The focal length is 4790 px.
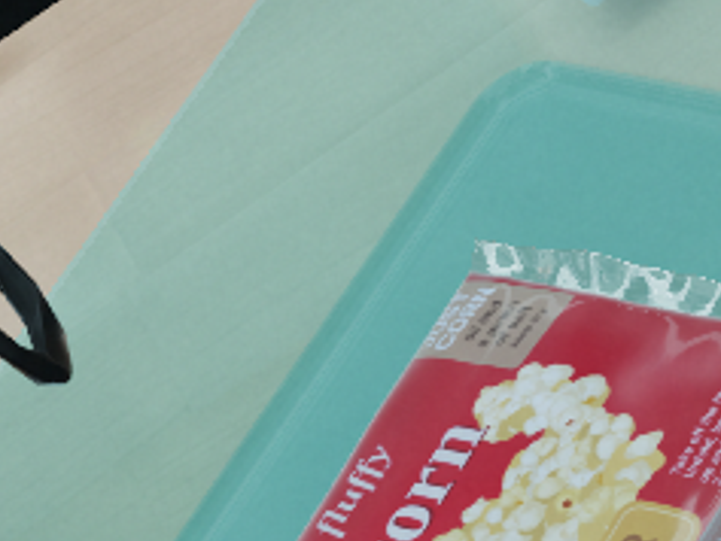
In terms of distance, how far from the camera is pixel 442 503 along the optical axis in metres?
0.946

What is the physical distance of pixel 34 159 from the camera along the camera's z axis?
3.654 feet

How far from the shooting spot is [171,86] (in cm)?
110.7

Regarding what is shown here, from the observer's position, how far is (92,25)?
3.727 ft

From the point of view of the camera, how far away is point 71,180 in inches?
43.39

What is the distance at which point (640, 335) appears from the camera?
3.137 ft

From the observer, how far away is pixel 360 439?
0.977m
